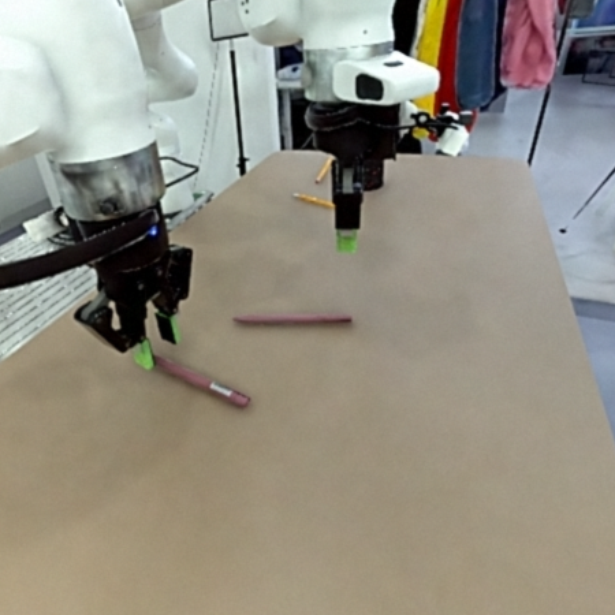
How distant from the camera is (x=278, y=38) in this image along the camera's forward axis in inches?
14.94

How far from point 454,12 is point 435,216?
54.72 inches

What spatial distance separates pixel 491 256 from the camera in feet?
2.020

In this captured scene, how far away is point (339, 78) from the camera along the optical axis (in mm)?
353

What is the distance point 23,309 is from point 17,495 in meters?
0.539

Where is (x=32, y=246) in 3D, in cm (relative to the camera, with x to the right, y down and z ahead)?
(-72.5, -16.0, 94.9)

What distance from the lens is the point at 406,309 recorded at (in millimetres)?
525

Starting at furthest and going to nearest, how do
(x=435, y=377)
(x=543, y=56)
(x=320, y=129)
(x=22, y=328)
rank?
(x=543, y=56), (x=22, y=328), (x=435, y=377), (x=320, y=129)

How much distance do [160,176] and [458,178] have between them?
0.711m

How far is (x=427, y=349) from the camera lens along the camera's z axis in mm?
473

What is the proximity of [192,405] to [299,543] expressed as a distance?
0.508 ft

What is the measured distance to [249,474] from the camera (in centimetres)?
36.1

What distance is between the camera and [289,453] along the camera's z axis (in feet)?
1.236

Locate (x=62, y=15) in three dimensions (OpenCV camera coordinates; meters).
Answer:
(-0.153, -0.182, 0.202)

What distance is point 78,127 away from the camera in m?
0.243

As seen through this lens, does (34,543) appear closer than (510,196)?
Yes

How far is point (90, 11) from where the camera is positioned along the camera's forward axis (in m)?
0.210

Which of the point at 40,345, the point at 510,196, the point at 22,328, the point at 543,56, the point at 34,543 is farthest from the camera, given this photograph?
the point at 543,56

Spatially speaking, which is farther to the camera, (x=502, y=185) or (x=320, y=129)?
(x=502, y=185)

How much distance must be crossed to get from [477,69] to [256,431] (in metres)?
1.736

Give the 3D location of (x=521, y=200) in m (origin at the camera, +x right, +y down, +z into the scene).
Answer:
(0.373, -0.202, 0.759)

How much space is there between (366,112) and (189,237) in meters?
0.415

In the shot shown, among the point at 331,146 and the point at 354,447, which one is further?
the point at 331,146
